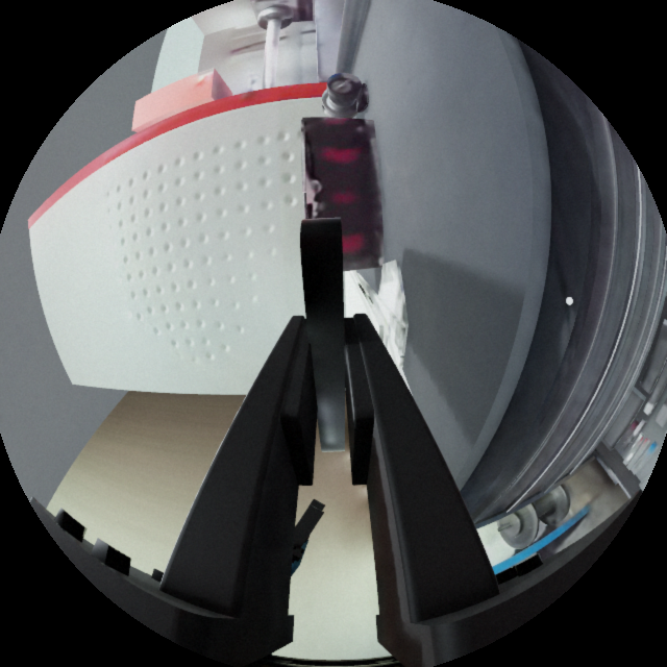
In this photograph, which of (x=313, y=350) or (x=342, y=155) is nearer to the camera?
(x=313, y=350)

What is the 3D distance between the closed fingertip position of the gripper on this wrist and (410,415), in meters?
0.046

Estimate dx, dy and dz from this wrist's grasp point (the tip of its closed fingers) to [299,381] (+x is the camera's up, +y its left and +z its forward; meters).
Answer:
(-0.003, 0.005, -0.034)

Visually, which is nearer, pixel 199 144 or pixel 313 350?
pixel 313 350

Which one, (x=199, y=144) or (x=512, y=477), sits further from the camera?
(x=199, y=144)

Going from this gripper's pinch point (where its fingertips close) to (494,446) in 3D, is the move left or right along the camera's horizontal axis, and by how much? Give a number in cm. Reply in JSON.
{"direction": "right", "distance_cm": 9.7}

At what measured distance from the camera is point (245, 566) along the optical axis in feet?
0.045

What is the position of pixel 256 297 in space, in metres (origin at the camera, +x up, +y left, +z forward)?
(0.083, 0.177, 0.532)

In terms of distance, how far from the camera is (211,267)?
493 mm

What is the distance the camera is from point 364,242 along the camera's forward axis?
0.263 metres

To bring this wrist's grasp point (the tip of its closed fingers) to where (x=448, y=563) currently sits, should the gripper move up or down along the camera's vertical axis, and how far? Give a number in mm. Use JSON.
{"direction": "down", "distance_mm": 16}

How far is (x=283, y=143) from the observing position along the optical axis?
38.8cm

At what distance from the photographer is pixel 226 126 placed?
355 millimetres

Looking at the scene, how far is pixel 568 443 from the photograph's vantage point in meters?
0.136

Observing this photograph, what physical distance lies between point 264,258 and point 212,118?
0.384m

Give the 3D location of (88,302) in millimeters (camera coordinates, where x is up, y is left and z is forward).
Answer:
(102, 811, 489)

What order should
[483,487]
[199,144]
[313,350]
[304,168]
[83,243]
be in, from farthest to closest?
[83,243], [199,144], [304,168], [483,487], [313,350]

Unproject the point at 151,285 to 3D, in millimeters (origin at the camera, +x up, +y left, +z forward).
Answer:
(127, 478, 495)

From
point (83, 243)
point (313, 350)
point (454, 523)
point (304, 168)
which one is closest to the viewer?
point (454, 523)

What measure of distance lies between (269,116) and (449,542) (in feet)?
2.022

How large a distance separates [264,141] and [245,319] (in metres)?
0.419

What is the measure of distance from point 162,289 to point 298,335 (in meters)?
0.632

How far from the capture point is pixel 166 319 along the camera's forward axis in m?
0.538

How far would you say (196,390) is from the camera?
63.7 cm

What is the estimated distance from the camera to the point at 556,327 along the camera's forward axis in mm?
77

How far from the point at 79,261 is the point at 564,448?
1137 mm

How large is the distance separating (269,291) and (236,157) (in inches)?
12.68
